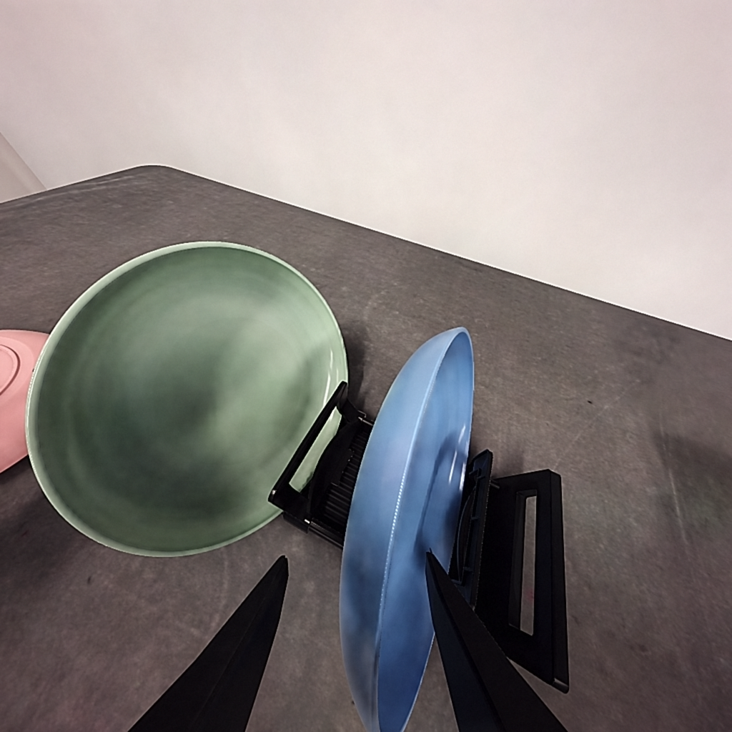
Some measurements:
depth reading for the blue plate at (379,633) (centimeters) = 6.3
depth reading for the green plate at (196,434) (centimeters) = 15.6
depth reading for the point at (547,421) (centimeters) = 30.4
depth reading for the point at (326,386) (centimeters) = 25.1
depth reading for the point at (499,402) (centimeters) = 31.2
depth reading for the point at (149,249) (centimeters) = 40.0
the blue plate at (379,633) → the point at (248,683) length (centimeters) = 4.4
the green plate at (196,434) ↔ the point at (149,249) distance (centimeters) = 42.7
